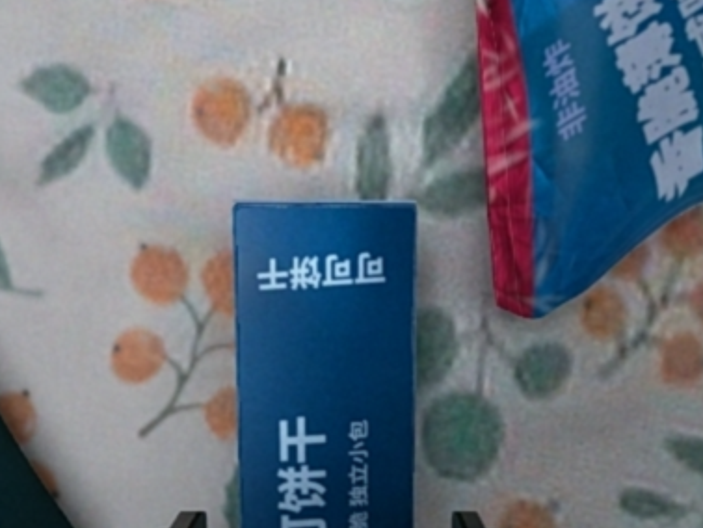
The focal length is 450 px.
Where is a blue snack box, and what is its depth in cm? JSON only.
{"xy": [344, 385], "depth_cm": 12.6}
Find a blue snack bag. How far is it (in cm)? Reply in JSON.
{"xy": [592, 12], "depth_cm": 12.9}
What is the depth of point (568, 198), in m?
0.139
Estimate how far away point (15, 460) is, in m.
0.167
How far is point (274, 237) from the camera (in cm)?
12.3
